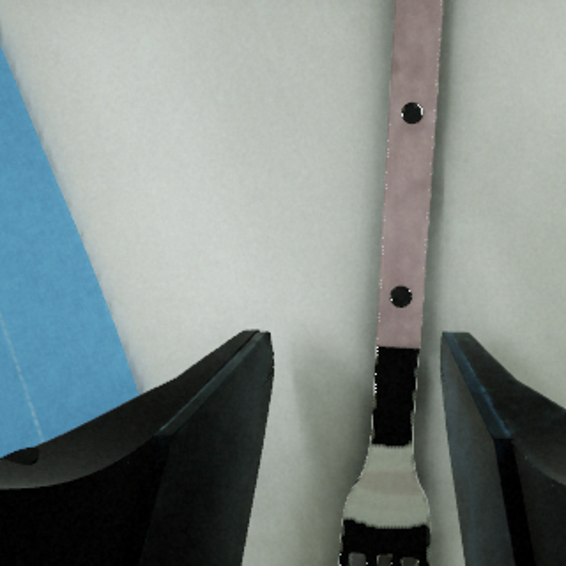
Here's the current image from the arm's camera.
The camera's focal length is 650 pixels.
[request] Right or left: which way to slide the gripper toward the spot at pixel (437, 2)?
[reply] Right.
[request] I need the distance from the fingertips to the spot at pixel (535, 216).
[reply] 60 millimetres.
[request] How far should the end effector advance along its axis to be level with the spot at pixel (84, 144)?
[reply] 55 millimetres.
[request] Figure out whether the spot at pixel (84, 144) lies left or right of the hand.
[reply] Left.
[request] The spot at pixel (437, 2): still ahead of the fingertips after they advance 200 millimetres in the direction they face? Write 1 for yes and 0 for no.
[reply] 0
